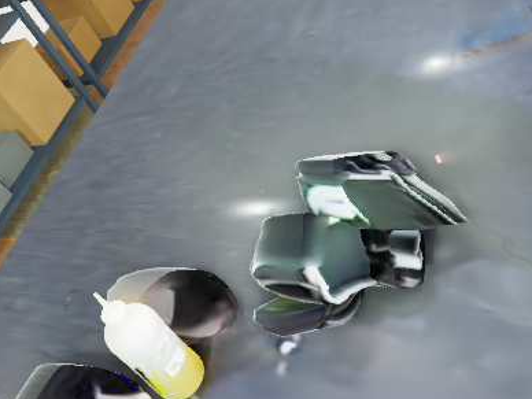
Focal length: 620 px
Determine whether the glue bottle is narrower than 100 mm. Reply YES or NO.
YES

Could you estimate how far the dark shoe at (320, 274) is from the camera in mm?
I'd estimate 689 mm.

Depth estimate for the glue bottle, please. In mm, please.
665 mm.

